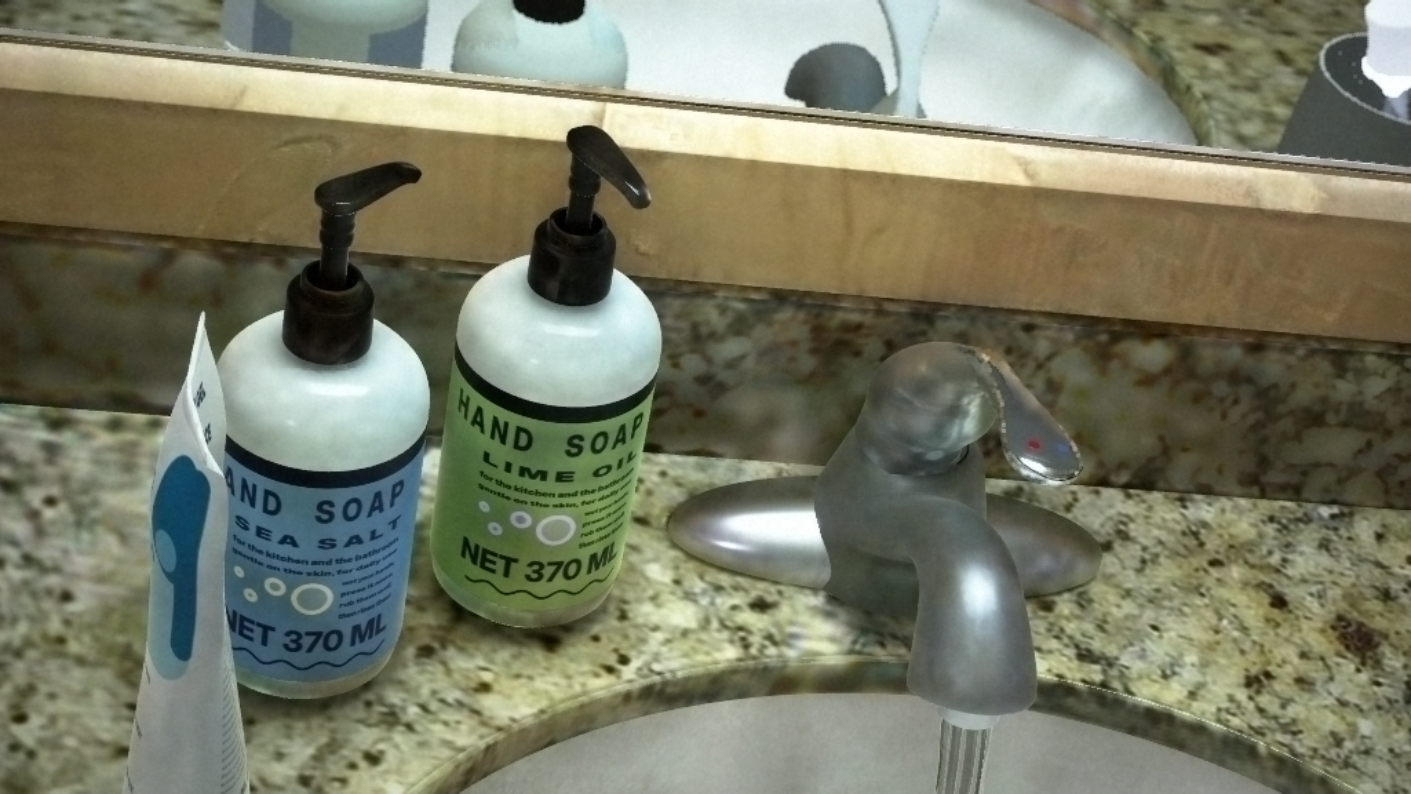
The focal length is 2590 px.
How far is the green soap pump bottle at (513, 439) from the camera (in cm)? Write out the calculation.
Actual size ≈ 6.6 cm
Opposite edges: (443, 428), (640, 460)
Apparent size = √((640 − 443)² + (460 − 428)²) = 200 px
Distance from the camera = focal length × actual size / apparent size = 2590 × 6.6 / 200 = 85.5 cm
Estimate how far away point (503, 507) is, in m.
0.853
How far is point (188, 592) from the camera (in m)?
0.681
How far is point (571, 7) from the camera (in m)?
0.879
